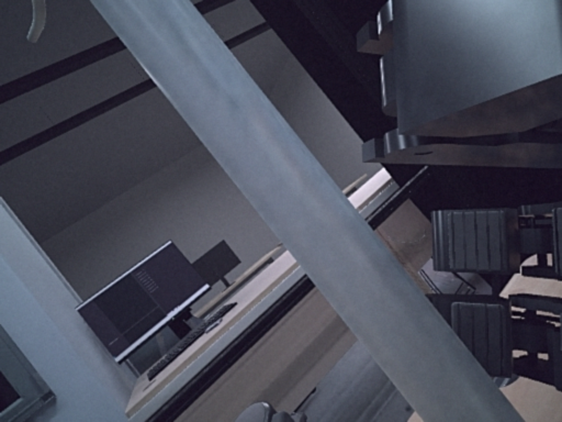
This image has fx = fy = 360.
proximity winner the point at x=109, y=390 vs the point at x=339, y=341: point at x=109, y=390
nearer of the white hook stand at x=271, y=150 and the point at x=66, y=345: white hook stand at x=271, y=150
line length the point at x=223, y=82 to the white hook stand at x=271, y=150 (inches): 0.7
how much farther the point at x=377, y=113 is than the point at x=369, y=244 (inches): 57.0
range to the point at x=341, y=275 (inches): 3.1
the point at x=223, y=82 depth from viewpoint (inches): 3.1
